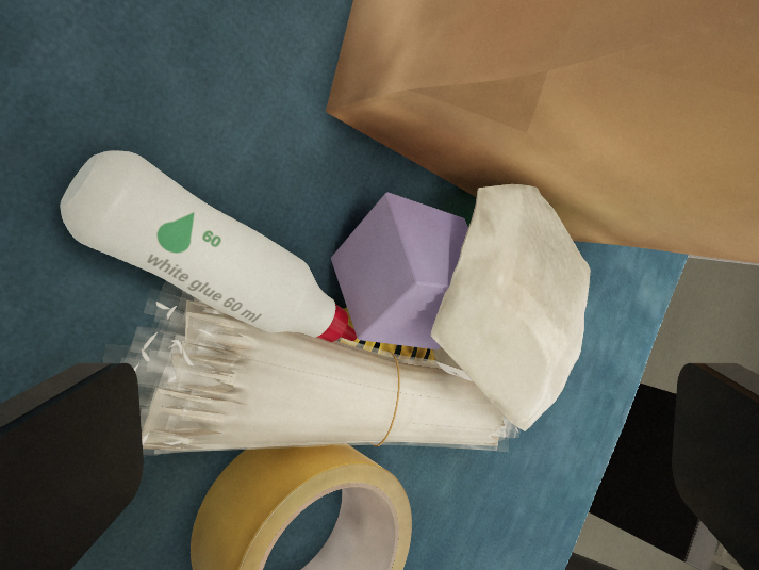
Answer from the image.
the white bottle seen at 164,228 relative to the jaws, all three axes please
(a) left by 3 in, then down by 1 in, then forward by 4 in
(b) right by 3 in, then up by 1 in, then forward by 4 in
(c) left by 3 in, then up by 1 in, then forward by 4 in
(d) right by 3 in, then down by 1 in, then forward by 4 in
c
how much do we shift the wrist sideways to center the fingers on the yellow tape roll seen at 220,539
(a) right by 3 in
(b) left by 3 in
b
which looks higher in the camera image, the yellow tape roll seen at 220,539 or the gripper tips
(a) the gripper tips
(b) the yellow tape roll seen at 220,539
a
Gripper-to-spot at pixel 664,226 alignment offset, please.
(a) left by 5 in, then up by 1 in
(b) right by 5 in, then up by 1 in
b
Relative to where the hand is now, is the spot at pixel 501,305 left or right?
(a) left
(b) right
b
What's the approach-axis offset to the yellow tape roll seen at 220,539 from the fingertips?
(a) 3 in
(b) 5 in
b
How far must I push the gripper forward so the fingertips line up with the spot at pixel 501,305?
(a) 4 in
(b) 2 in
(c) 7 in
c
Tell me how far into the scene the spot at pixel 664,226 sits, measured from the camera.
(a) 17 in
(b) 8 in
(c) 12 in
c
